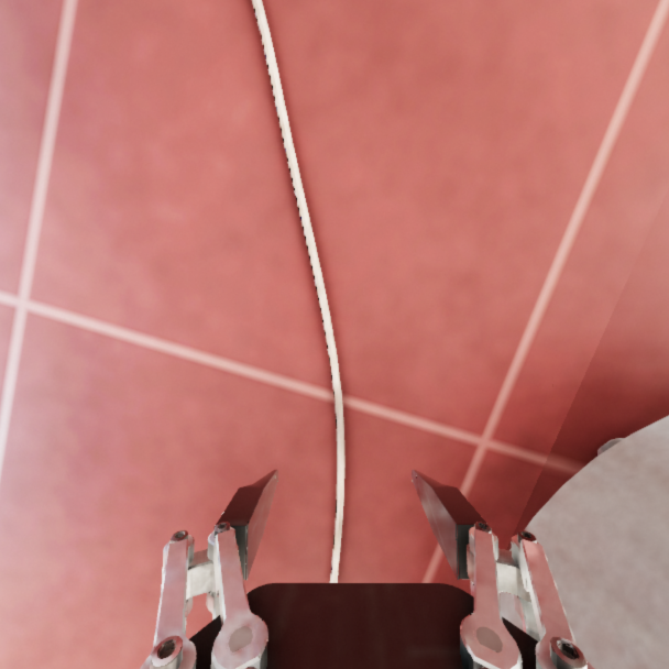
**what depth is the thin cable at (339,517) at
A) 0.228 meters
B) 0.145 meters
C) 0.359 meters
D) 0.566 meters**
A

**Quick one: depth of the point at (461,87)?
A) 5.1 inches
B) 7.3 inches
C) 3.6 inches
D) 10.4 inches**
B

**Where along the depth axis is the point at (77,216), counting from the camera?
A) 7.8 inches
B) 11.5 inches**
A

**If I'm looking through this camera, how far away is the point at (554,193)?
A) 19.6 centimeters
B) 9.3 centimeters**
A

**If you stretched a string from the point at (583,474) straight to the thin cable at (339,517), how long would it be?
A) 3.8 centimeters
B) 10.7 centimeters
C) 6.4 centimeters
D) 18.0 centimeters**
D

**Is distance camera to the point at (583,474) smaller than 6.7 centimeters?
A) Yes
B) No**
B

